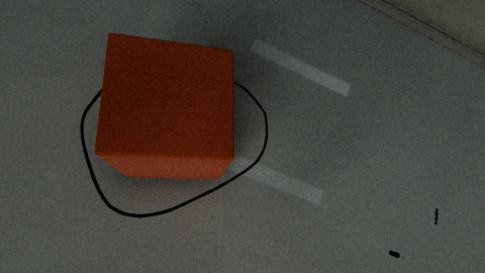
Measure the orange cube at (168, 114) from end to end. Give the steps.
True size ≈ 6.2 cm
Edge pixels: (161, 177), (177, 42)
Apparent size = √((177 - 161)² + (177 - 42)²) = 136 px
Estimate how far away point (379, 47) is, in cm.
19.9
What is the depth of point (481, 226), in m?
0.182
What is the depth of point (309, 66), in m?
0.178
